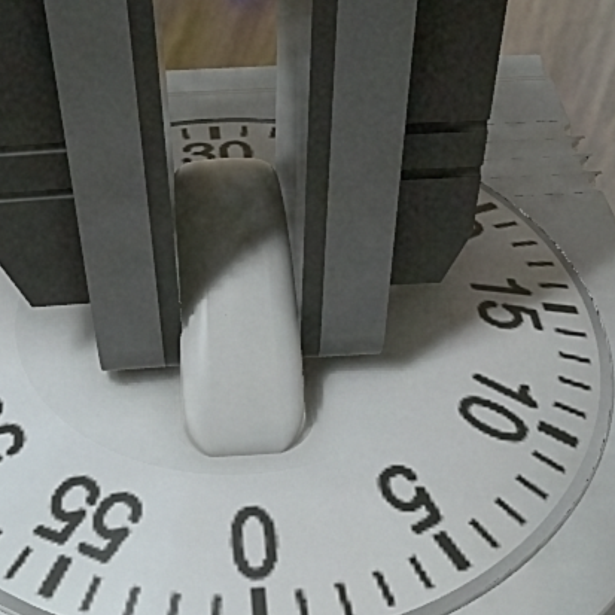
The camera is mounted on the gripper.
Which sits in front relative to the camera, the spot at pixel (282, 201) or the spot at pixel (97, 29)?
spot at pixel (97, 29)
Can you tell how far the spot at pixel (389, 373) is from the camera (centimetres)? No need to be exact. Leave out the unit.
10
Could you check if the spot at pixel (313, 130) is closer to the camera than 20 cm?
yes
What distance separates the spot at pixel (542, 565) from the camera (centimetres)? No need to be exact. Leave out the unit.
10
What's the distance to the spot at pixel (435, 481) from the camera position (centimetres)? No need to be exact. Leave out the unit.
10
Could you estimate how far the spot at pixel (152, 600) is from the camera (centimetres)? No need to be exact. Leave out the unit.
9
How far do you reckon the spot at pixel (389, 373) is from the spot at pixel (542, 565) (centimetres)? No need to be exact. Leave out the unit.
2
what is distance between the spot at pixel (313, 130) and the spot at pixel (282, 201)
Use centimetres. No need to be exact. Leave out the unit.
2
